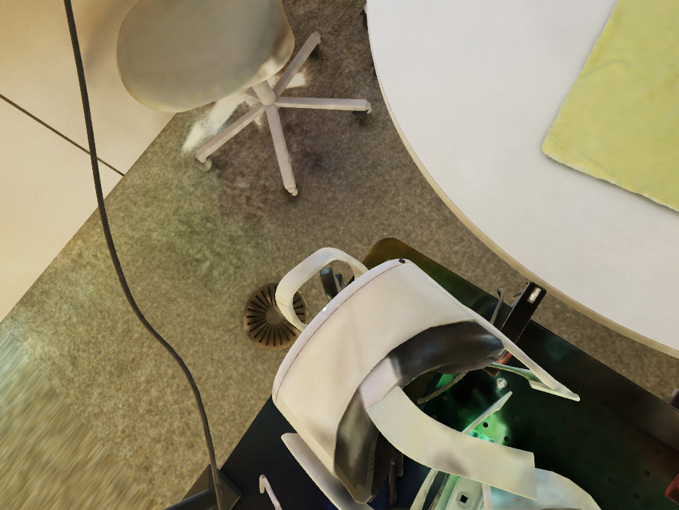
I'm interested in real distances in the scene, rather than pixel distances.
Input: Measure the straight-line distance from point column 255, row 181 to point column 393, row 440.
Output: About 4.5 feet.
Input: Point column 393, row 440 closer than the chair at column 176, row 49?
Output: Yes.
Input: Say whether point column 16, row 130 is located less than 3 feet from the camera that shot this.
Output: No.
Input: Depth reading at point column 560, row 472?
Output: Close to 1.5 feet.
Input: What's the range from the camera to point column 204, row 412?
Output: Maybe 1.2 feet.
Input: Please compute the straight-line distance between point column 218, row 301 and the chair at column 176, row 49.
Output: Roughly 2.5 feet.
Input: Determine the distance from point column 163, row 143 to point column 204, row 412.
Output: That's roughly 5.1 feet.
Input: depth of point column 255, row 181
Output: I'd say 5.1 feet.
